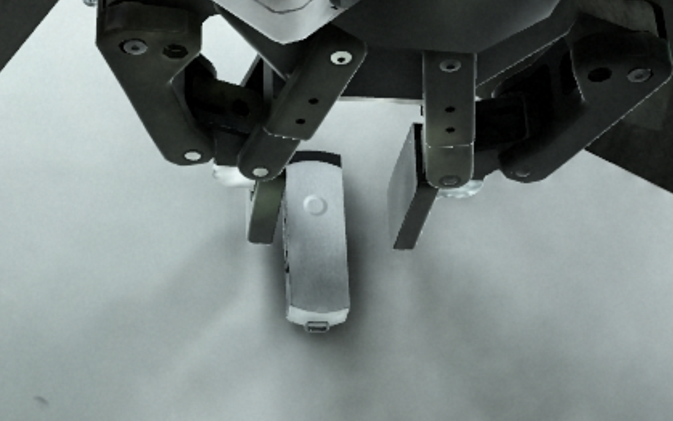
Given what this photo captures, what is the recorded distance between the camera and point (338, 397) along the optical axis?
0.426m

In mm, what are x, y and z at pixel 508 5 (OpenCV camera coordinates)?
(34, -41, 306)

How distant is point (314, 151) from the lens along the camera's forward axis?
45.6cm

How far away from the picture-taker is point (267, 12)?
0.231 m

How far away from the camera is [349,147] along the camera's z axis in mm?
470

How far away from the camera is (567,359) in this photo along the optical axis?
443 mm

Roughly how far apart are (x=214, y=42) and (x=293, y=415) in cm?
12.9

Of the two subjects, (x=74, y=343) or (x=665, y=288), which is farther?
(x=665, y=288)

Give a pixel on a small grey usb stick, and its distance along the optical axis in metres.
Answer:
(317, 203), 0.446 metres

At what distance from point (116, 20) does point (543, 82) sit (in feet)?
0.396

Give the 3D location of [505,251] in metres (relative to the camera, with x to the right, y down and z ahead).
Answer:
(0.051, 0.012, 0.459)

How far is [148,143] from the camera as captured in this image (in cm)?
46.0

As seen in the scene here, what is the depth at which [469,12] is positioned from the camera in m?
0.304

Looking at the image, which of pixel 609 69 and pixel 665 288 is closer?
pixel 609 69

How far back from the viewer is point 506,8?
1.007 ft

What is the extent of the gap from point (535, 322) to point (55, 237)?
5.59 inches

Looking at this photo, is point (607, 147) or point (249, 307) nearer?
point (249, 307)

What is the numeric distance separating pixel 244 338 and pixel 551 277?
9.5 cm
